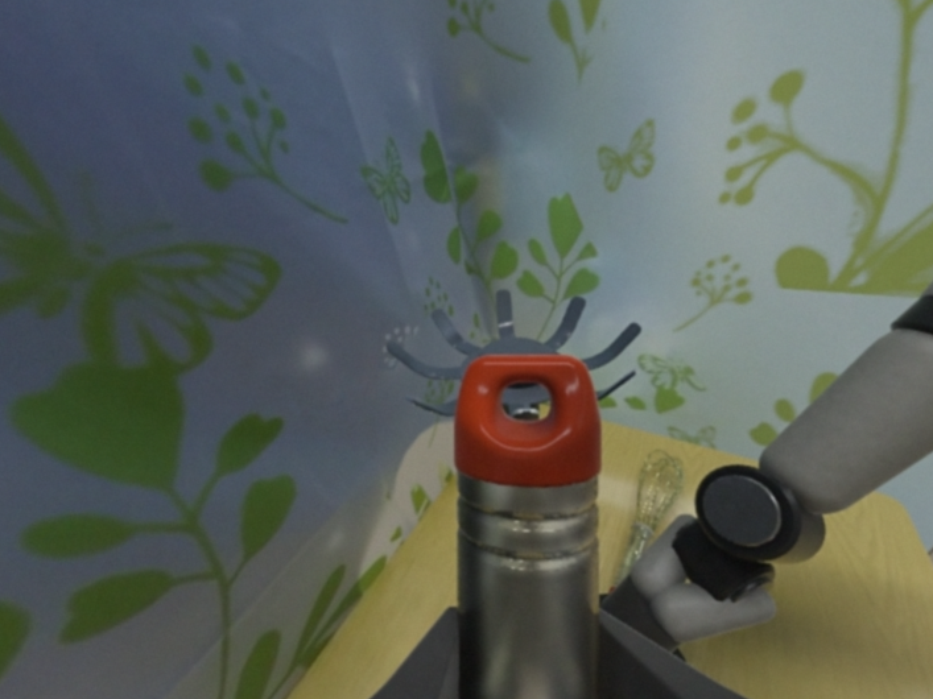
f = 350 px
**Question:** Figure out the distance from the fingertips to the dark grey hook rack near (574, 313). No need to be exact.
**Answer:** ~0.12 m

